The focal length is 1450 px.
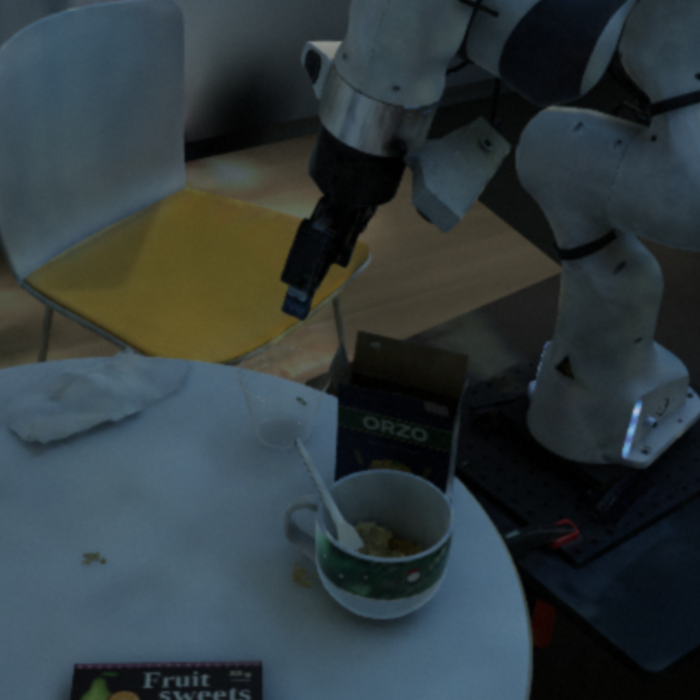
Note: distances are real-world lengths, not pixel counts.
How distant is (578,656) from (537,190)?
1.359 metres

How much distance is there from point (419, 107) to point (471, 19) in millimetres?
78

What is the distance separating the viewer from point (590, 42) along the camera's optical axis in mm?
1082

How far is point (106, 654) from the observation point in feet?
4.034

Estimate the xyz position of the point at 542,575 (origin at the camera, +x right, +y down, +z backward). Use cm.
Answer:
(20.9, 24.4, -157.3)

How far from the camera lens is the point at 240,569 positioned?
51.96 inches

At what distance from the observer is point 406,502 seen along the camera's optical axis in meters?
1.316

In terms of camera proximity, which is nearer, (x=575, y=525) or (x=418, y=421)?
(x=418, y=421)

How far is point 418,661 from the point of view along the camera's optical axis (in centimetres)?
123.9

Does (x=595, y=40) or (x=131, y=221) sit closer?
(x=595, y=40)

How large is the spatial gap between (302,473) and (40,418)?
26.7cm

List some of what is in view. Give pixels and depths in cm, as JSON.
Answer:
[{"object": "white spoon", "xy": [343, 535], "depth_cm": 129.3}, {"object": "clear plastic container", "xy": [293, 378], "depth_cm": 149.1}]

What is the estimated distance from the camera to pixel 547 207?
1547 millimetres

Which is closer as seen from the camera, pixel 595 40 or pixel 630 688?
pixel 595 40

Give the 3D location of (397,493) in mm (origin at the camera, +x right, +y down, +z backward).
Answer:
(43, 130, -1314)

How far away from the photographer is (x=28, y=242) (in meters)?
2.249

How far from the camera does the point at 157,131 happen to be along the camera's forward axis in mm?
2405

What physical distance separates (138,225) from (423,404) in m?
1.209
